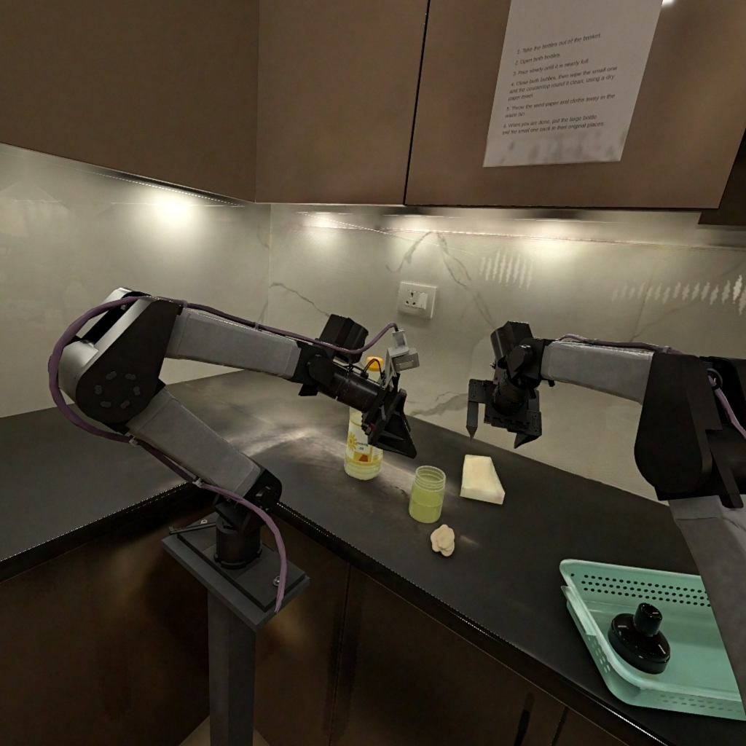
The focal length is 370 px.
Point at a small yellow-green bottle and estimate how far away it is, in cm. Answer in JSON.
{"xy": [424, 512], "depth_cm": 69.0}
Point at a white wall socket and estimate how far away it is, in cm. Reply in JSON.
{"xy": [414, 301], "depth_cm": 111.0}
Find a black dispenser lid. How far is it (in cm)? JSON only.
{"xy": [631, 634], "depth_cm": 48.2}
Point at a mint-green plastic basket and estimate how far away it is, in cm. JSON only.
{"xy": [699, 651], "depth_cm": 50.4}
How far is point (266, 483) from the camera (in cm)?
52.9
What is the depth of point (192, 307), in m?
0.415
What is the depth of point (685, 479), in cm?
31.6
